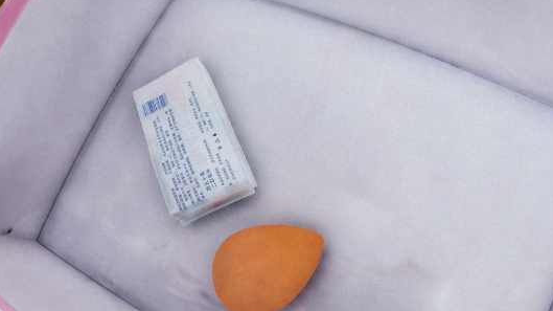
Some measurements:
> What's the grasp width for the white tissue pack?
Approximately 1.8 inches.
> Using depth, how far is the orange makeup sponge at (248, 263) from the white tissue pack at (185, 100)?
Approximately 3.8 inches.
